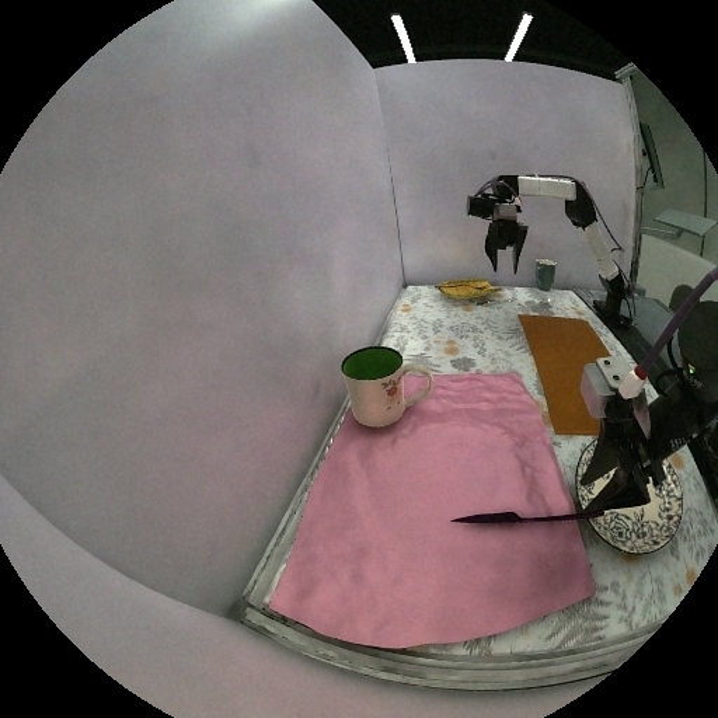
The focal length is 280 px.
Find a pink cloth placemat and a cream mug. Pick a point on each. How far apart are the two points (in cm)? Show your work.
Pink cloth placemat: at (452, 449), depth ≈ 40.7 cm
Cream mug: at (384, 365), depth ≈ 50.8 cm
Difference in the image plane ≈ 16.5 cm
Depth difference = 50.8 - 40.7 = 10.1 cm
Straight-line distance = √(difference in the image plane² + depth difference²) = √(16.5² + 10.1²) = 19.3 cm
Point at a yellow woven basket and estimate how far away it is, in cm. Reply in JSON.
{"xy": [473, 293], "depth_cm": 84.5}
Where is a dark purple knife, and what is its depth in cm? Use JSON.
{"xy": [492, 516], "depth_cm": 29.0}
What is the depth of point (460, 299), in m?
0.911
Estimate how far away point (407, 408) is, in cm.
50.5
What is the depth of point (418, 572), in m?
0.255
